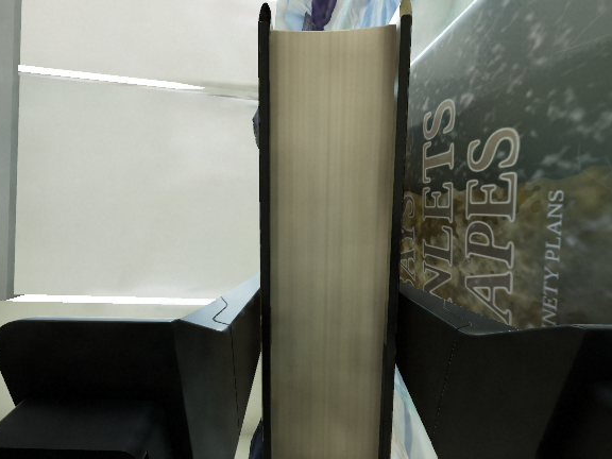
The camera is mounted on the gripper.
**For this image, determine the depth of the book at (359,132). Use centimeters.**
7.4

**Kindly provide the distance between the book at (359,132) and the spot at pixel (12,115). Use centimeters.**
193.4

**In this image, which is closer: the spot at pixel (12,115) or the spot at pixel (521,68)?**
spot at pixel (521,68)

